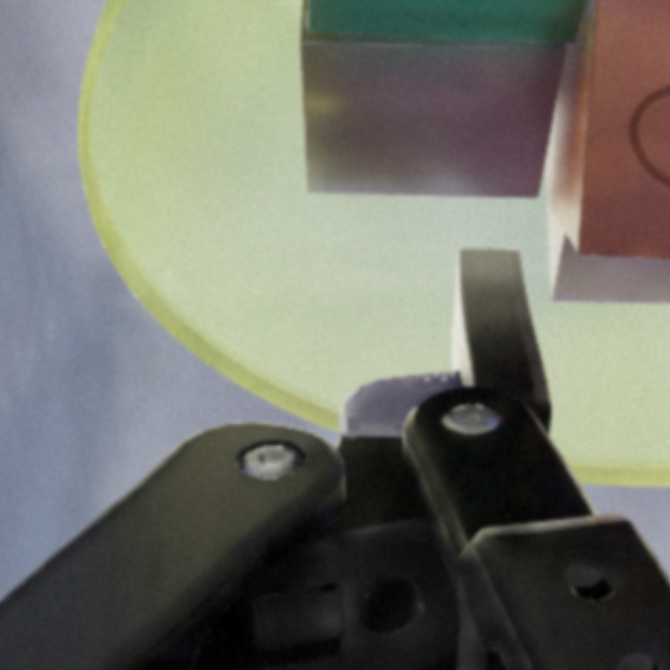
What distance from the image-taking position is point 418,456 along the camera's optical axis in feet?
0.402

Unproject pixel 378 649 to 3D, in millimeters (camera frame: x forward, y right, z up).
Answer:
(129, 4, -26)

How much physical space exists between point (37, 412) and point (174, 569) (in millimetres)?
98

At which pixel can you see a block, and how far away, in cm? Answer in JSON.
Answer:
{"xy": [357, 92], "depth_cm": 15.1}

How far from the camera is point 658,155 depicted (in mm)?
137

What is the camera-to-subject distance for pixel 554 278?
0.596 ft

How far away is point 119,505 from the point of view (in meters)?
0.116

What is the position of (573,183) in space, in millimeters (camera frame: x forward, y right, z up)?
(145, 23, 14)

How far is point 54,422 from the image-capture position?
8.28 inches

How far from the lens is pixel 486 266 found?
16.3 cm

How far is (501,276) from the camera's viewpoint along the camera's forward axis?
0.528ft

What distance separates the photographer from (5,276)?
19.2 cm

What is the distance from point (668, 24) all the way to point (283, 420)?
105mm
